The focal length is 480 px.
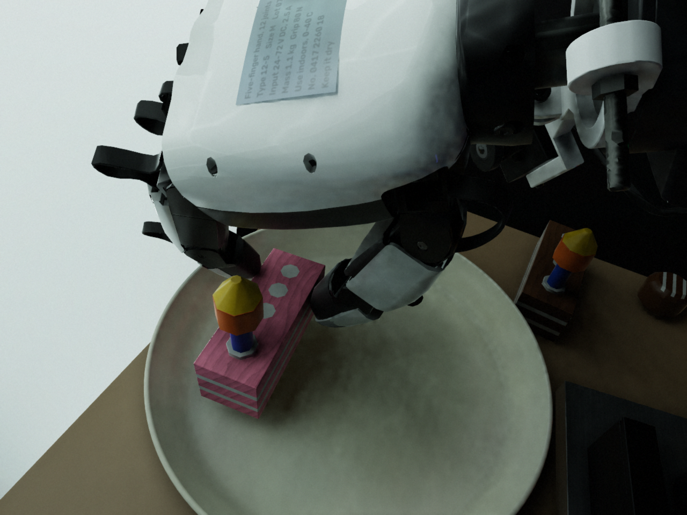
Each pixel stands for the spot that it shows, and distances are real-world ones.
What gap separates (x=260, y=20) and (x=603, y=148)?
105 mm

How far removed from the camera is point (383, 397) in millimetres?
247

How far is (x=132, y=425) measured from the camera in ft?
0.757

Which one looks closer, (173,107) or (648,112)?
(648,112)

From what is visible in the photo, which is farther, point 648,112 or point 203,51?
point 203,51

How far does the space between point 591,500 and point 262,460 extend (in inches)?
5.84

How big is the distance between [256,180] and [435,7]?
0.064 metres

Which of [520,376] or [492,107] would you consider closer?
[492,107]

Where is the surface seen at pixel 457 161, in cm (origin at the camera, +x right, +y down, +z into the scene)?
(3.1, -2.6, 13.1)

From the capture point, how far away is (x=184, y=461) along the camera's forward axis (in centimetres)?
20.6

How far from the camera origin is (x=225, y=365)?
20.4cm

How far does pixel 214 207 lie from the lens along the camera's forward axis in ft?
0.488

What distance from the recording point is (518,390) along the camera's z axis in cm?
25.0

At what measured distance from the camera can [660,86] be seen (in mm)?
104

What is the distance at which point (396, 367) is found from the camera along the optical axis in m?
0.261

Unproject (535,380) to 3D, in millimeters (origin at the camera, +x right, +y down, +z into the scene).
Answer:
(98, 63, 244)

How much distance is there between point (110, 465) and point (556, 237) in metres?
0.287
